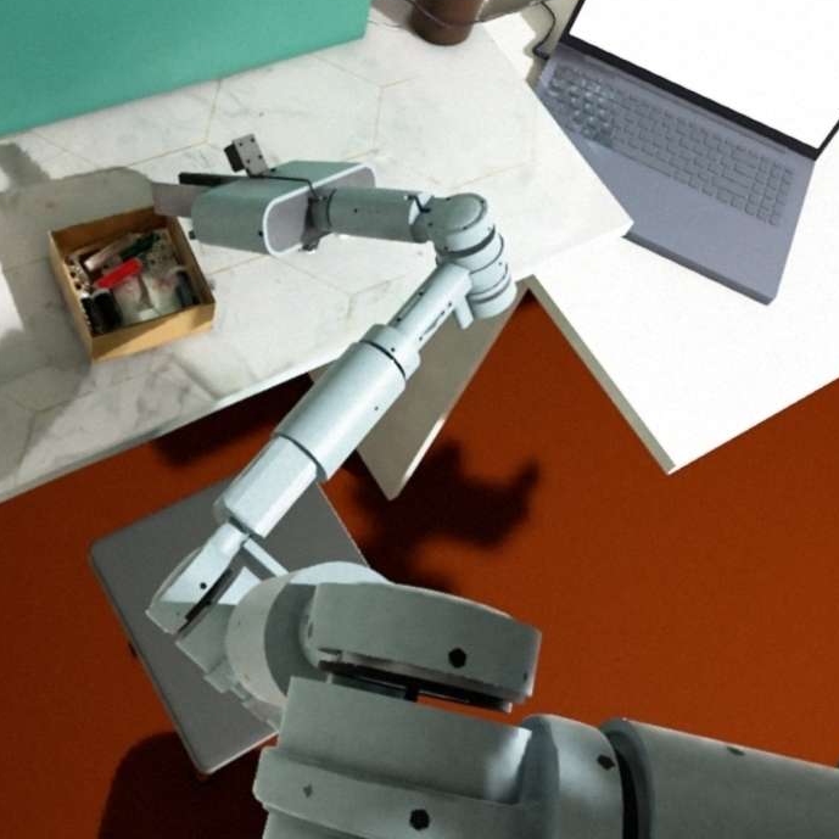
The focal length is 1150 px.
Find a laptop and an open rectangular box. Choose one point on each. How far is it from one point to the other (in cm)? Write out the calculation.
Laptop: pixel (728, 18), depth ≈ 138.8 cm
Open rectangular box: pixel (140, 219), depth ≈ 113.1 cm
Gap across the image ≈ 72.7 cm
Depth gap = 138.8 - 113.1 = 25.7 cm
Total distance = sqrt(gap across the image^2 + depth gap^2) = sqrt(72.7^2 + 25.7^2) = 77.1 cm
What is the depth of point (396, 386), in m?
0.852
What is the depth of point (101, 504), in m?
1.894
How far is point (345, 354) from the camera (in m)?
0.856
